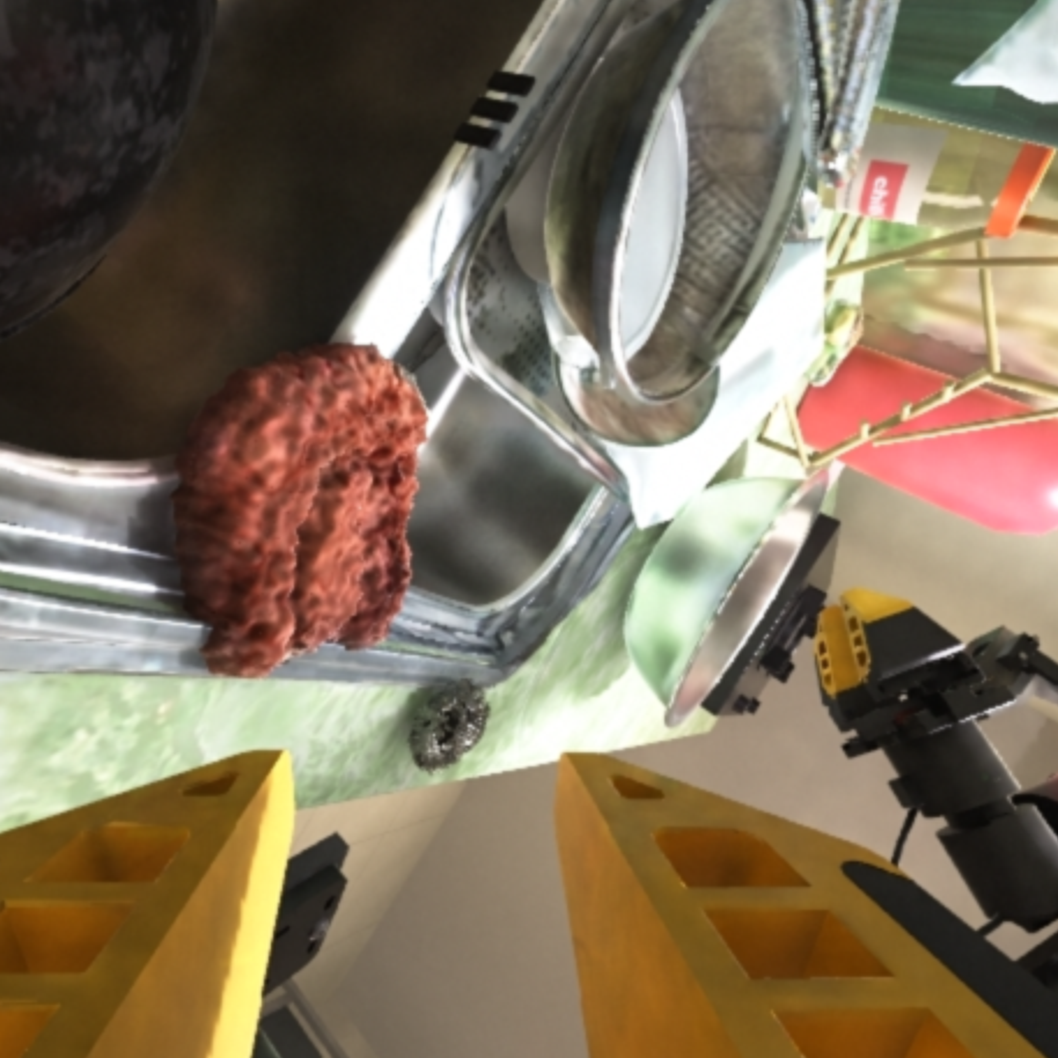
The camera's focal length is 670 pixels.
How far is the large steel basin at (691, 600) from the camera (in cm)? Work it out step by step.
True size ≈ 20.6 cm
Edge pixels: (646, 684), (771, 477)
Size in the image = √((771 - 646)² + (684 - 477)²) = 242 px
Depth = focal length · true size / size in the image = 670 · 20.6 / 242 = 57.0 cm
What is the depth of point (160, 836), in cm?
6.9
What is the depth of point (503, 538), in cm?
51.4
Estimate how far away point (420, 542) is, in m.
0.494
